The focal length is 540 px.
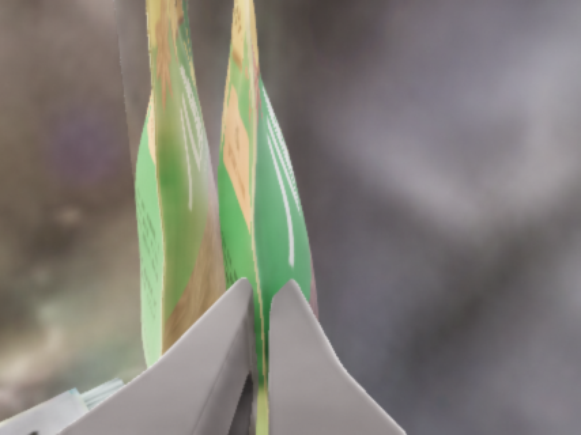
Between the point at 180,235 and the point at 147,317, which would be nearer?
the point at 180,235

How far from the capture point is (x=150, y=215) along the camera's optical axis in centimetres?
12.1

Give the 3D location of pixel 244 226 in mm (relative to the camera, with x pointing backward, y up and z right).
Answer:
(-86, -1, -7)

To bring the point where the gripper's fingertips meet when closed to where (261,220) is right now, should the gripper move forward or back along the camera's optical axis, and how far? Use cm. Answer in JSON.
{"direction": "back", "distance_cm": 2.1}

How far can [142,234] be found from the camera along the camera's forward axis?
0.435 feet

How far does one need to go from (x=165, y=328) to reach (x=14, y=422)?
0.355 metres

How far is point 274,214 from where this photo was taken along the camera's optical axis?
0.078 m

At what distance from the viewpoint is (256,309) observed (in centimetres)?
8.0

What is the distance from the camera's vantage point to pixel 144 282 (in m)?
0.132

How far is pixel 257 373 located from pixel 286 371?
0.037m

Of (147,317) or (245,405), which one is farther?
(147,317)

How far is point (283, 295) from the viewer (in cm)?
7.8

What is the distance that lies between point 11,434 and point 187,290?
347 mm

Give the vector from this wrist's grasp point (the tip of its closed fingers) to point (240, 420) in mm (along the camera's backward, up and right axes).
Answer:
(15, -14, -3)

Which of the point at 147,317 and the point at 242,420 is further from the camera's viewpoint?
the point at 147,317

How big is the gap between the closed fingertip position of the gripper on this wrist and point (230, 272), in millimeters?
15

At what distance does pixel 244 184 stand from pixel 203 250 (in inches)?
2.11

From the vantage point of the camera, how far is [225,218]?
10.5 cm

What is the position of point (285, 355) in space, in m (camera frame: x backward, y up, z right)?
(-0.058, -0.015, -0.001)

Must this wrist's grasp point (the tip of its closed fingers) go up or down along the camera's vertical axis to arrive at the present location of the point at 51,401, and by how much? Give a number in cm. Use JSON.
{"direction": "down", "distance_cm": 12.2}

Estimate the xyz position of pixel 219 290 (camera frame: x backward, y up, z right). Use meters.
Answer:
(-0.162, -0.022, -0.021)

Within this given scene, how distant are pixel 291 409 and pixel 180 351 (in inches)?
0.68

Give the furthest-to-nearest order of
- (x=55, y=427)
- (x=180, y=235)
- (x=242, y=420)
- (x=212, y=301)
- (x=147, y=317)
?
(x=55, y=427) > (x=212, y=301) > (x=147, y=317) > (x=180, y=235) > (x=242, y=420)

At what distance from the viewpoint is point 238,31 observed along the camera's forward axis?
0.099 meters

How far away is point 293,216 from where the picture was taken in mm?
93

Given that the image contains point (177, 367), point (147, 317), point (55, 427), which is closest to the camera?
point (177, 367)

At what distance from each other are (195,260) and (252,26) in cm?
5.7
